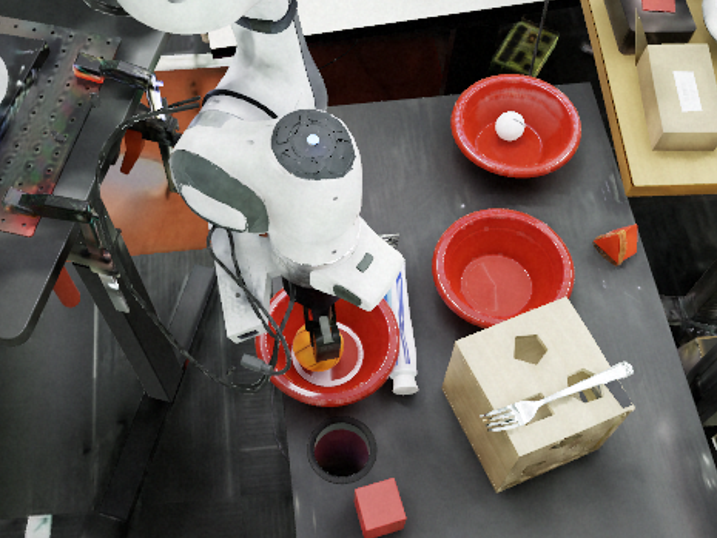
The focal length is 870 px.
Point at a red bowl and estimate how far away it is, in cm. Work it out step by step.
Pixel: (520, 250)
Opposite edges: (435, 286), (561, 240)
Apparent size = √((561 − 435)² + (286 − 240)²) = 134 px
Actual size ≈ 17.6 cm
Distance = focal length × actual size ÷ apparent size = 870 × 17.6 ÷ 134 = 114.3 cm
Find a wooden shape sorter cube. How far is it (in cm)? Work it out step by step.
Pixel: (549, 335)
Opposite edges: (462, 427), (604, 356)
Apparent size = √((604 − 462)² + (427 − 356)²) = 159 px
Actual size ≈ 18.5 cm
Distance = focal length × actual size ÷ apparent size = 870 × 18.5 ÷ 159 = 101.2 cm
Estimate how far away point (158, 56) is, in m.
1.087
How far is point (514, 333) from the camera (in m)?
0.951
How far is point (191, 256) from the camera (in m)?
2.016
